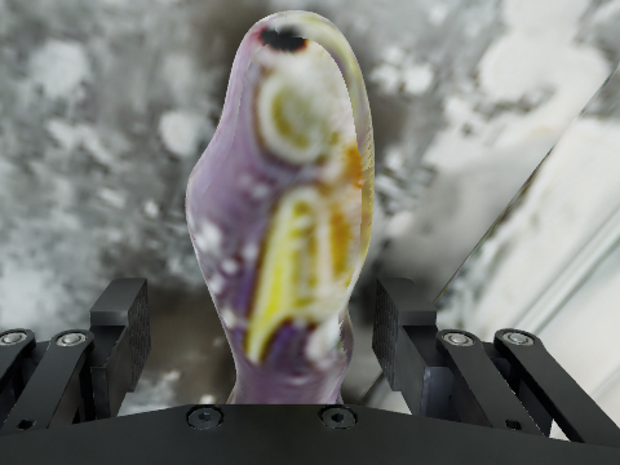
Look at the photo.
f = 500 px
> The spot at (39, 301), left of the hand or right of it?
Left
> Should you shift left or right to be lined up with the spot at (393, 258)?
Right
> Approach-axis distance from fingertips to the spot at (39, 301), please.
About 9 mm
